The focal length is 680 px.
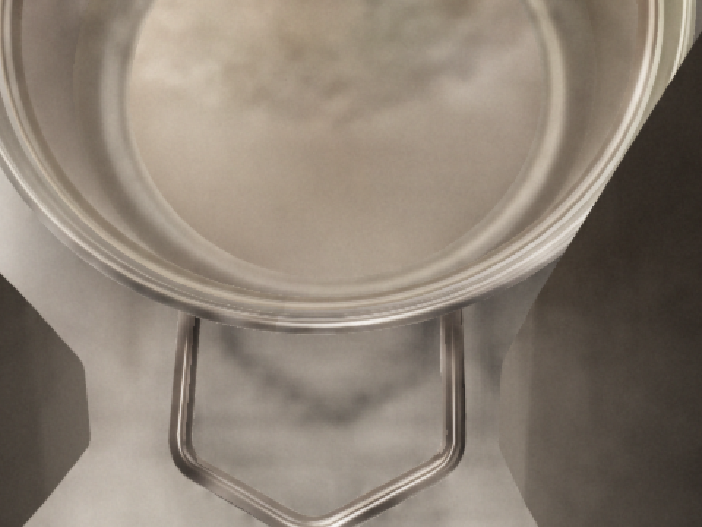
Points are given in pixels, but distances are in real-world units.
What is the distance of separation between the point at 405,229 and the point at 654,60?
0.145ft

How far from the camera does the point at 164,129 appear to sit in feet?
0.393

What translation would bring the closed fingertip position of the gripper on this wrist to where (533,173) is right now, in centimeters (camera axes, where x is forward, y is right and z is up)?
(2.5, 3.8, 3.3)

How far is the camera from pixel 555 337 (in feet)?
0.221

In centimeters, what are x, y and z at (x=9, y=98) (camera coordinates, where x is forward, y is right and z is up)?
(9.4, -4.7, 2.3)

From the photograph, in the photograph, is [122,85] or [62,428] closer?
[62,428]

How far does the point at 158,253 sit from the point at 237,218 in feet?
0.048

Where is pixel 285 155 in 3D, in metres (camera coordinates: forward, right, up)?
(0.118, -0.011, 0.019)

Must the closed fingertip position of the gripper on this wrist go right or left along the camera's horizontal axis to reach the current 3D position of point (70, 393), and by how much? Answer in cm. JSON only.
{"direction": "left", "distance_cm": 2.7}

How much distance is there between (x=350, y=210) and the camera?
11.5 cm

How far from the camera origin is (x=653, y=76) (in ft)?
0.300

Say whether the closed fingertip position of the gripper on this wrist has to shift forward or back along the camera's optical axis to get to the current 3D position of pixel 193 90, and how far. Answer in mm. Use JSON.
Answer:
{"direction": "forward", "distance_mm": 31}

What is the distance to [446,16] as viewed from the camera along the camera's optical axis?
12.3 centimetres

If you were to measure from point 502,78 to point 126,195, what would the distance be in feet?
0.224

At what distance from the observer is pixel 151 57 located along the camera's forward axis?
0.123m

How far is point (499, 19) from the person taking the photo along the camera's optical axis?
123mm

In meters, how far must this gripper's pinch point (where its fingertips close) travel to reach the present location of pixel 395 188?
0.043

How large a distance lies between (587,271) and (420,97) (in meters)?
0.068

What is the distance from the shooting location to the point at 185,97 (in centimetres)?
12.1

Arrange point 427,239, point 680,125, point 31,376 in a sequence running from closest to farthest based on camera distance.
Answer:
point 680,125 < point 31,376 < point 427,239

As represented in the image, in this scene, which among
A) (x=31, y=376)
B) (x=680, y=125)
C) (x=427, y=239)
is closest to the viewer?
(x=680, y=125)

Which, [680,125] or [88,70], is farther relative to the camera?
[88,70]

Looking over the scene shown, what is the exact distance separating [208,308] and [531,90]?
0.071 metres

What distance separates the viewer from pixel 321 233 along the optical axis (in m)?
0.114

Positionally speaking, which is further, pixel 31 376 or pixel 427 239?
pixel 427 239

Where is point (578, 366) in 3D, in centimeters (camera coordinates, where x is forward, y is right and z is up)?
(6.2, 2.0, -0.9)

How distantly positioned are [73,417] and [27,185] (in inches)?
1.18
